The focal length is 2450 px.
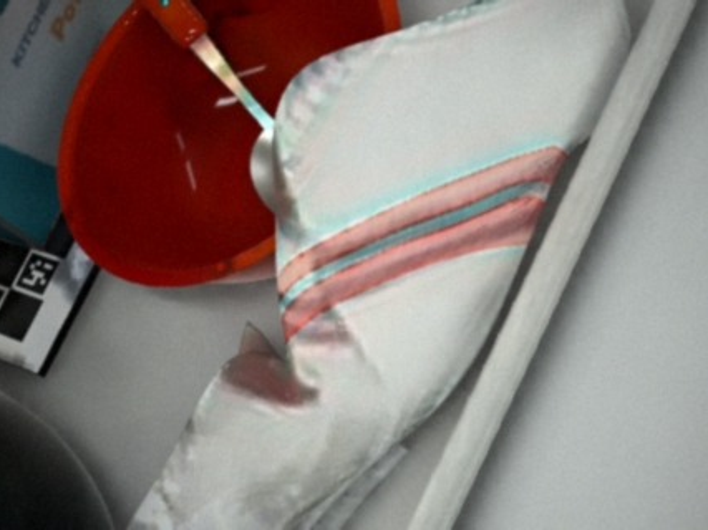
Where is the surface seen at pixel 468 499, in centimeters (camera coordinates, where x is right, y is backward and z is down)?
(4.2, -89.1, 8.5)

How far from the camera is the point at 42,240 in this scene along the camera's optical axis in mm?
1049

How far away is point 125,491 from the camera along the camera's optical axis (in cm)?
97.7

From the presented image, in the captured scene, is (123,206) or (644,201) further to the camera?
(123,206)

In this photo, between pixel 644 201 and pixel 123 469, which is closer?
pixel 644 201

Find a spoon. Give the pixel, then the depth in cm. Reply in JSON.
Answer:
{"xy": [196, 35], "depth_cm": 99.7}

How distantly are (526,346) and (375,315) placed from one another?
57 mm

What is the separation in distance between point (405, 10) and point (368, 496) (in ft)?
0.72

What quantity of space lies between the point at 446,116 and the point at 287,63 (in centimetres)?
15.1

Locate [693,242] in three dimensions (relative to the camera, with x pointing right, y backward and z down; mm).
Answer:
(123, -889, -8)

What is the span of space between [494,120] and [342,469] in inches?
5.45

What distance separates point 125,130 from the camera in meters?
1.02

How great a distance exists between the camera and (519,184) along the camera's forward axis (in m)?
0.88

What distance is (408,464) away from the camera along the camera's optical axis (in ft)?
2.97

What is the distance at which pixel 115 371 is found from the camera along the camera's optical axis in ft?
3.31

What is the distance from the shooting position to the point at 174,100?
40.50 inches

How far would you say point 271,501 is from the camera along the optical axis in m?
0.89
